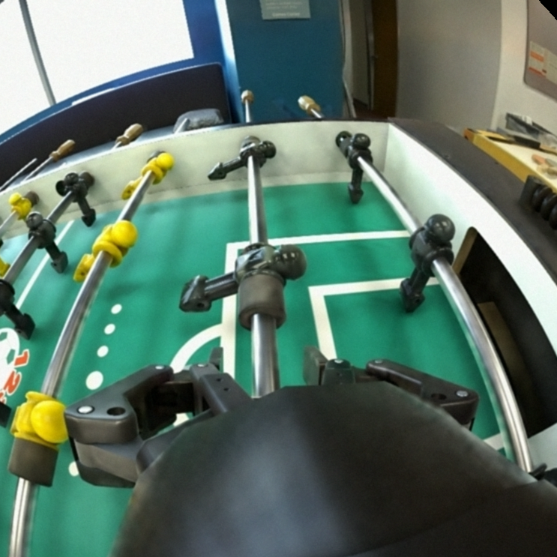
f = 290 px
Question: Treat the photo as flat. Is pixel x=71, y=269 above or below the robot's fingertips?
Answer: Above.

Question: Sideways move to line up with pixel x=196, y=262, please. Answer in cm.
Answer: 7 centimeters to the left.

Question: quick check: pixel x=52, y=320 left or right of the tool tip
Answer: Left.

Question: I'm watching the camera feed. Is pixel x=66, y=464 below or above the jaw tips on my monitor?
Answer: Below.

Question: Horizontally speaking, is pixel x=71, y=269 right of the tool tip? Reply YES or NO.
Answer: NO.

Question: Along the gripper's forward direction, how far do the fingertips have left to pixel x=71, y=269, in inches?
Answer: 8 inches.

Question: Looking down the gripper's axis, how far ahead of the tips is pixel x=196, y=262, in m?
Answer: 0.18 meters.

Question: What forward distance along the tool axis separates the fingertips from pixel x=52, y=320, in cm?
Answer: 14 centimeters.

